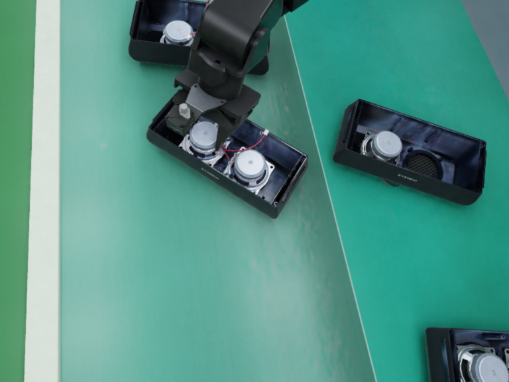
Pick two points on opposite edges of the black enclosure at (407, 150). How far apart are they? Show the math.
Physical size ≈ 23.3 cm
Edges: (340, 128), (484, 177)
Apparent size = √((484 − 340)² + (177 − 128)²) = 152 px
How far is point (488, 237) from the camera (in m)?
0.618
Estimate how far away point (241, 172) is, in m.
0.559
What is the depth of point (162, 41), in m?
0.657
